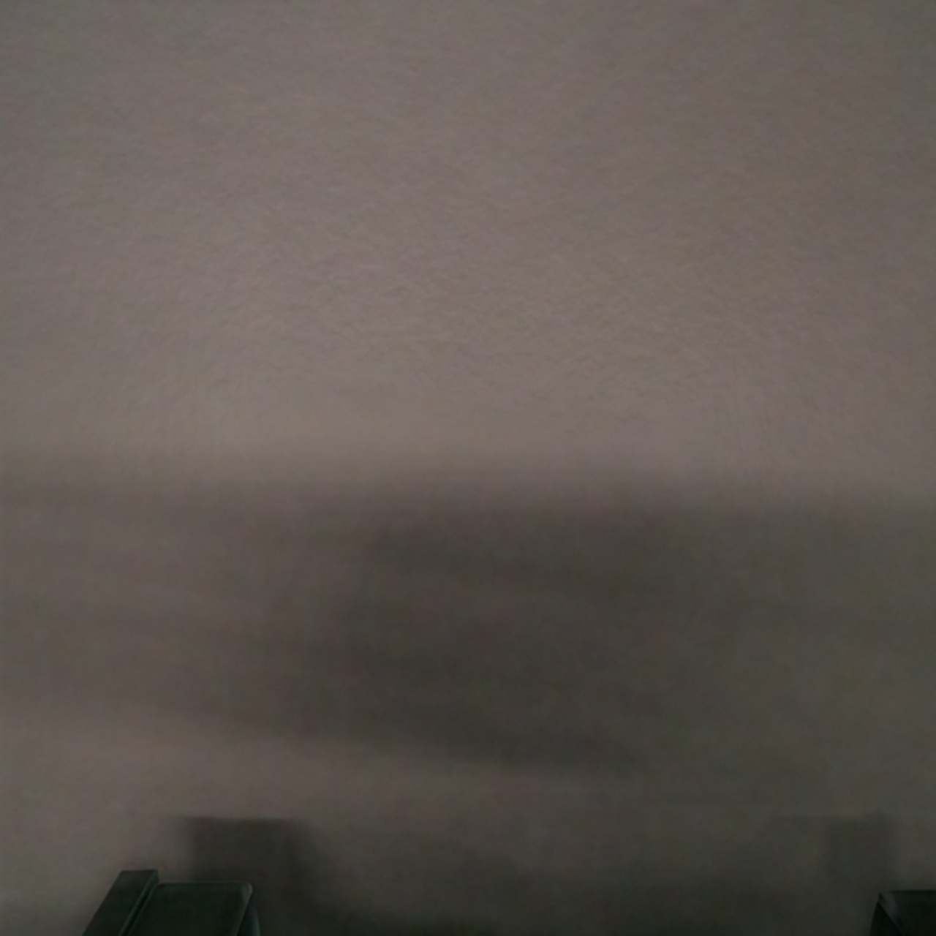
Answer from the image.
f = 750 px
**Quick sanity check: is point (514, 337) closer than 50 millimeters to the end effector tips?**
No

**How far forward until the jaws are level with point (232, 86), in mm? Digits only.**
22

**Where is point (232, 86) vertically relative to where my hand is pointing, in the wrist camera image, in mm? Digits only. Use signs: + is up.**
100

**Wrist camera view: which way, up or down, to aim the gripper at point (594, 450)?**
up

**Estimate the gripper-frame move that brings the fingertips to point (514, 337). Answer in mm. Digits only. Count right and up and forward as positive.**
(-4, 68, 17)

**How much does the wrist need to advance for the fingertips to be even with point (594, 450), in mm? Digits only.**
14

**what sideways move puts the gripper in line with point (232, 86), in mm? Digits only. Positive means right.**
-41

